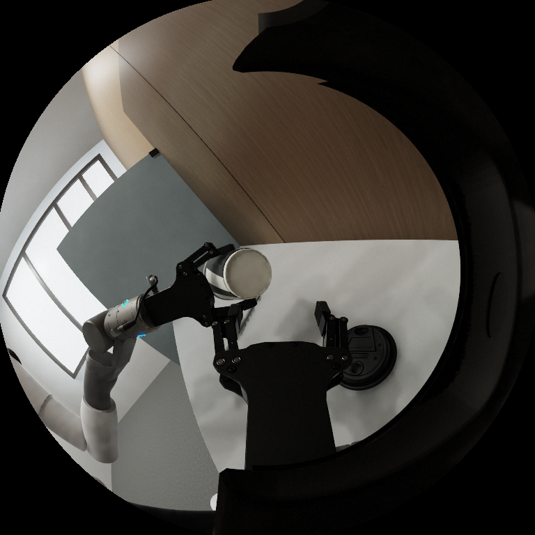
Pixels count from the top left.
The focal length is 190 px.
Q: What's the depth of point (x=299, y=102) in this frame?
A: About 21.5 cm
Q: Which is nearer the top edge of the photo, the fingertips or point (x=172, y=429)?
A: The fingertips
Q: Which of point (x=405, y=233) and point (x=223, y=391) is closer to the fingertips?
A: Point (x=223, y=391)
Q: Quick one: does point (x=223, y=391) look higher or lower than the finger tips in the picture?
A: Lower
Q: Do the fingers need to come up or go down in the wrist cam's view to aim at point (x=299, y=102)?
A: Up
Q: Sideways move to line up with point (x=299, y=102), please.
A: 4.2 cm right
